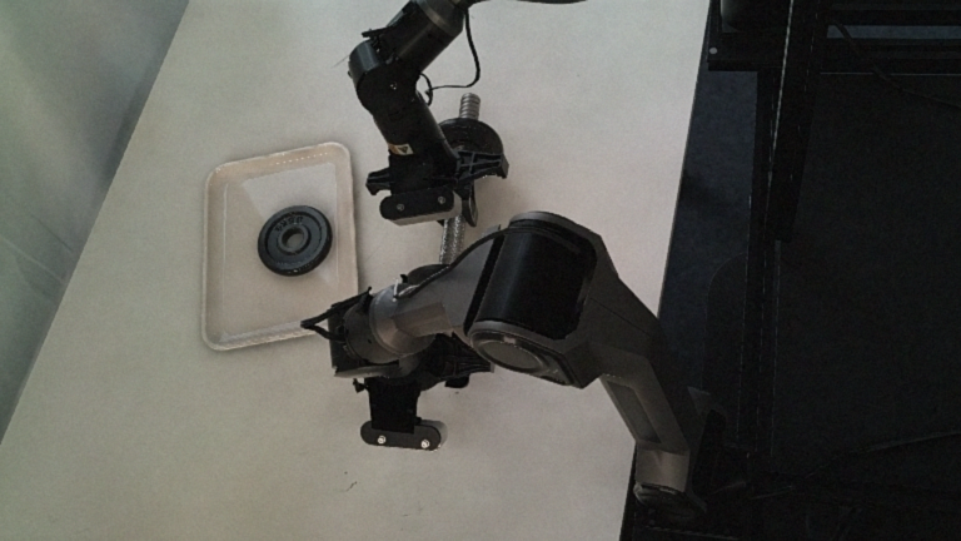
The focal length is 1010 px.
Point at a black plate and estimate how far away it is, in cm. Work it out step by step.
Pixel: (272, 251)
Opposite edges: (257, 241), (332, 241)
Span in the image = 332 - 257 = 75 px
True span ≈ 9.5 cm
Distance = focal length · true span / span in the image = 1010 · 9.5 / 75 = 127.9 cm
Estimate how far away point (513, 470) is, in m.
1.069
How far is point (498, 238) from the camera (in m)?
0.700
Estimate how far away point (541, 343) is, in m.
0.632
